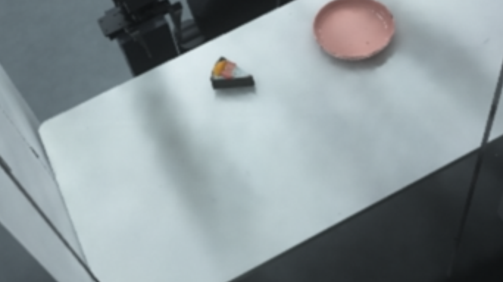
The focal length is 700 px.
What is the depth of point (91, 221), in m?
1.58
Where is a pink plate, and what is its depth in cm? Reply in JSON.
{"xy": [340, 27], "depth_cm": 177.6}
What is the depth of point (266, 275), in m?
2.20
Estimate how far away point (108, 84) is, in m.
2.78
